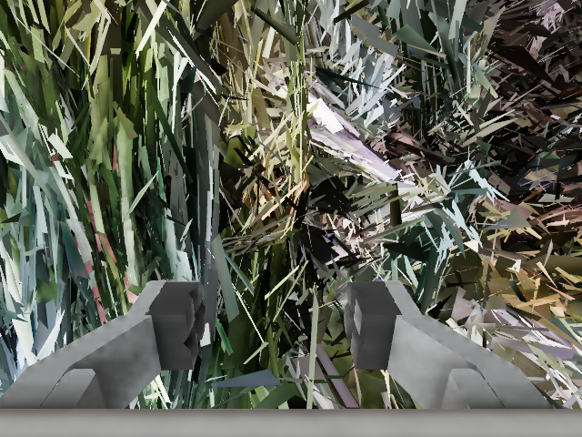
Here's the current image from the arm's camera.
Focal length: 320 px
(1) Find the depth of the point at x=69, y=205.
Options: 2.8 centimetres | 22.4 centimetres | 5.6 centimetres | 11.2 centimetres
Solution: 22.4 centimetres
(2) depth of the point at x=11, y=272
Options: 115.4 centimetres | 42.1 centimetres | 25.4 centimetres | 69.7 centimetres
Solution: 25.4 centimetres
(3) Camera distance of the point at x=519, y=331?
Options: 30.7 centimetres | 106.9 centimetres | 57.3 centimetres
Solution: 30.7 centimetres
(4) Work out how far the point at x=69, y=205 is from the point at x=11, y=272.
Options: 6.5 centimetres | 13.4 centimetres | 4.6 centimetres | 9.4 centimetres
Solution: 9.4 centimetres
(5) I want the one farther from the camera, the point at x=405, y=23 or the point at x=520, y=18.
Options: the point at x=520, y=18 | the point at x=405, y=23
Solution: the point at x=520, y=18
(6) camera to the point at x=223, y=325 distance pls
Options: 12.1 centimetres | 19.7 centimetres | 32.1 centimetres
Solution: 32.1 centimetres
